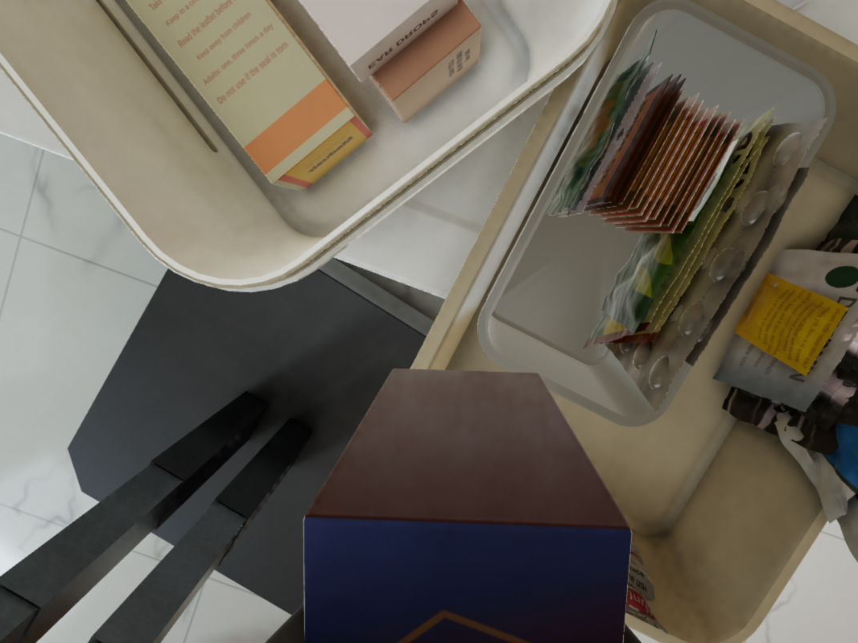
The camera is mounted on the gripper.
range to the silver blister pack seen at (641, 360) from gripper tips (cm): 17
sideways move to the green sachet seen at (653, 249) (cm): right by 8
Euclidean distance to the pale green carton seen at (297, 141) from fingertips (cm): 21
camera depth of the green sachet seen at (653, 249) (cm): 27
EE vertical move in image to aim at the green sachet seen at (653, 249): up
